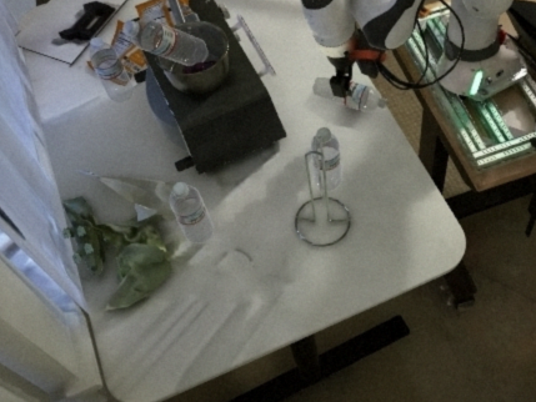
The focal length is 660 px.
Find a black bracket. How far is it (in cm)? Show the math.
Position in the image: (81, 29)
Edges: (72, 39), (103, 3)
Span in the image = √((103 - 72)² + (39 - 3)²) = 48 px
Physical span ≈ 13.4 cm
Distance = focal length × physical span / span in the image = 660 × 13.4 / 48 = 184.2 cm
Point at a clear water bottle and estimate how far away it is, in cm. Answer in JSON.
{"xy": [110, 79], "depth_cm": 158.1}
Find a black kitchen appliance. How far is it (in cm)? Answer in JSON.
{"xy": [218, 125], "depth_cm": 141.8}
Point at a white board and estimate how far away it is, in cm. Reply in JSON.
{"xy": [63, 3], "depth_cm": 185.2}
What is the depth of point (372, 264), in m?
1.423
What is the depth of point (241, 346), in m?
1.327
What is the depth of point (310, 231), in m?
1.466
